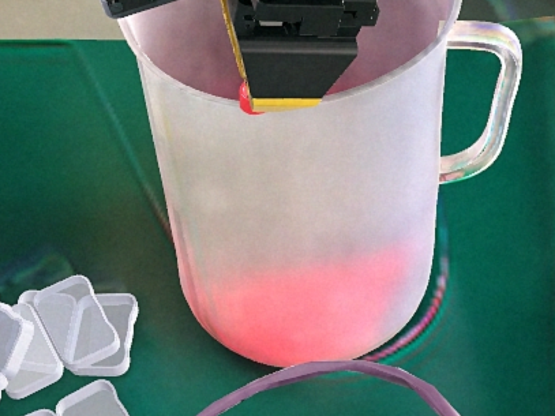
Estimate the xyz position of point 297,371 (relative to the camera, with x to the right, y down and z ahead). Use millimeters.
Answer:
(8, 64, 803)

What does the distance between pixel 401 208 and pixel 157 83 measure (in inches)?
6.61

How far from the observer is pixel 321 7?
0.94 meters

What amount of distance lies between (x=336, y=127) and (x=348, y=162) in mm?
32

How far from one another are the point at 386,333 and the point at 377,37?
182 millimetres

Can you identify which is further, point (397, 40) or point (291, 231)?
point (397, 40)

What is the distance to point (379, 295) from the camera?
122.7 centimetres

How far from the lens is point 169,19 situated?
3.982 ft

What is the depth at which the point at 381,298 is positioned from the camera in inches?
48.41

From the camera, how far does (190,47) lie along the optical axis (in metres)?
1.24

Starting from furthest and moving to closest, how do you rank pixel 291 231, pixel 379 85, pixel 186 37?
pixel 186 37 → pixel 291 231 → pixel 379 85

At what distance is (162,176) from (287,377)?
0.41m

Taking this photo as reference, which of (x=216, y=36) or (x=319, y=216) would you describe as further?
(x=216, y=36)

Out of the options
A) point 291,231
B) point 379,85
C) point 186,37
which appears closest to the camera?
point 379,85

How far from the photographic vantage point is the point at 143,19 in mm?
1178

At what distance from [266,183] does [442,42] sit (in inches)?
4.87

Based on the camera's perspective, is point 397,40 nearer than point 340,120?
No

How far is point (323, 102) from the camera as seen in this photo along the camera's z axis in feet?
3.51

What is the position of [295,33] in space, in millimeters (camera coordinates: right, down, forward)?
(9, -84, 980)

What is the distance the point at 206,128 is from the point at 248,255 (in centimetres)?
10.4

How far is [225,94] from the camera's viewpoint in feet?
4.24

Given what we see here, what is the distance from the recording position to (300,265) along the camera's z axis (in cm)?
118.5

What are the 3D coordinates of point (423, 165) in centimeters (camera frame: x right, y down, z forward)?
(8.4, -2.4, 117.9)
